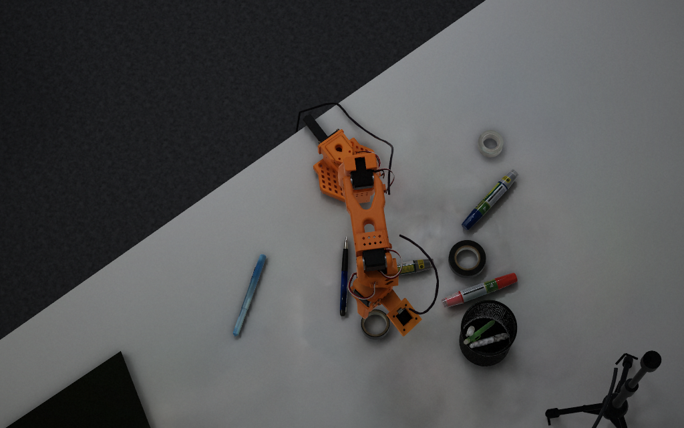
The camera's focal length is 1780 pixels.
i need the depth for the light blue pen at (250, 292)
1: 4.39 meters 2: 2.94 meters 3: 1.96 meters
2
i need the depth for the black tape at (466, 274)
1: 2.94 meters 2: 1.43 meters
1
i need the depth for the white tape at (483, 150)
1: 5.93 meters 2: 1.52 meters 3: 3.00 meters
3
